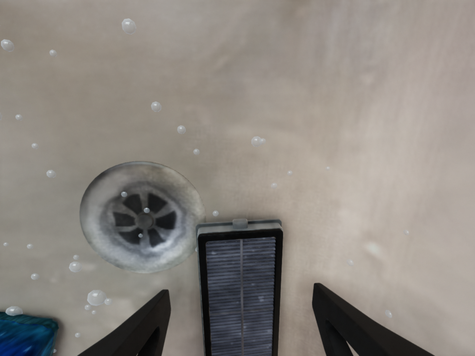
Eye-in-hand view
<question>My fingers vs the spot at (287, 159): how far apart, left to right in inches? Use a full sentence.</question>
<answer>Taken left-right from the claw, the spot at (287, 159) is located 1.1 in to the right.</answer>
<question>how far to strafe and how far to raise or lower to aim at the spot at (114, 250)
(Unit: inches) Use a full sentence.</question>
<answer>The horizontal and vertical correction to target the spot at (114, 250) is 2.9 in to the left and 0.5 in up.</answer>
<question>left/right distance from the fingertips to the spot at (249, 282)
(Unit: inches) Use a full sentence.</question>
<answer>Relative to the jaws, the side-to-side position of the spot at (249, 282) is 0.2 in to the right.</answer>
